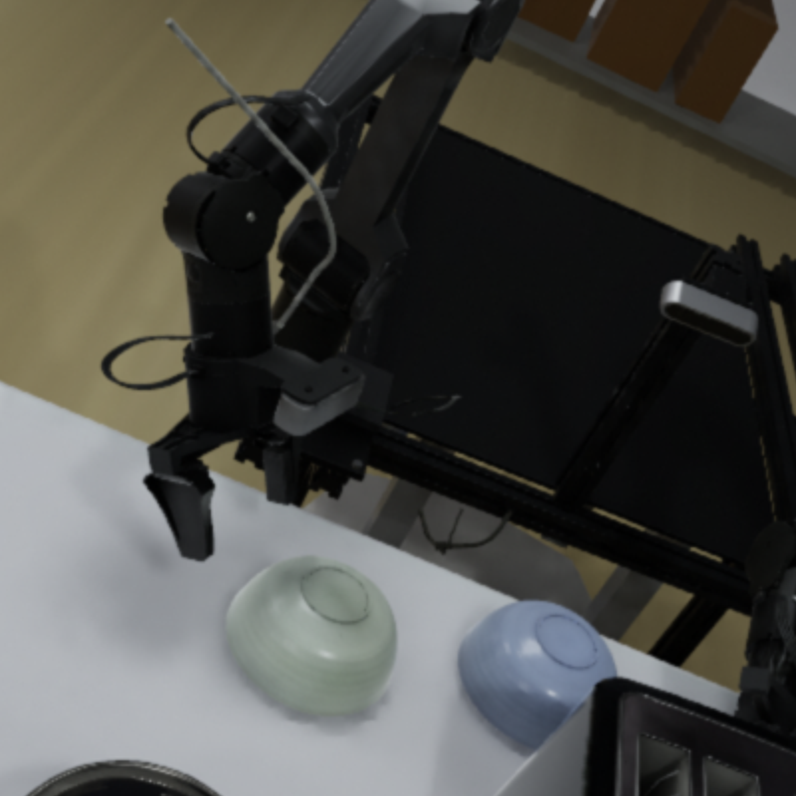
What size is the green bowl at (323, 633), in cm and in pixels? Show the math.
True span ≈ 12.5 cm
Edges: (256, 576), (378, 698)
Span in the image = √((378 − 256)² + (698 − 576)²) = 173 px
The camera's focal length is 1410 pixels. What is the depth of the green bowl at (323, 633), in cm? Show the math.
Depth = focal length × true span / span in the image = 1410 × 12.5 / 173 = 101.9 cm
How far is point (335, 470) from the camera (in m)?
1.25
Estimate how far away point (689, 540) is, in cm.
144.4
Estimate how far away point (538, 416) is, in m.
1.50
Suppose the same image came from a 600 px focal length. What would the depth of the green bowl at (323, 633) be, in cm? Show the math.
Depth = focal length × true span / span in the image = 600 × 12.5 / 173 = 43.4 cm
